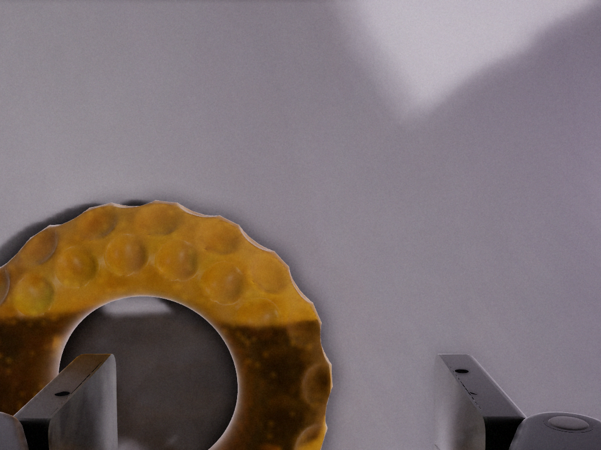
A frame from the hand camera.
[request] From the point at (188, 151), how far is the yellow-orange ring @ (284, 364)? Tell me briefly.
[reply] That's roughly 58 millimetres.
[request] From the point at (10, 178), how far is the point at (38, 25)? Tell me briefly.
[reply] That's roughly 39 millimetres.
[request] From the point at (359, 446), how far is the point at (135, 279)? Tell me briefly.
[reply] That's roughly 73 millimetres.
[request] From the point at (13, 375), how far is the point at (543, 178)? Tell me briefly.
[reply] That's roughly 135 millimetres.
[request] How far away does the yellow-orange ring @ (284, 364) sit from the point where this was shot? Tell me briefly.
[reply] I'd say 165 millimetres.
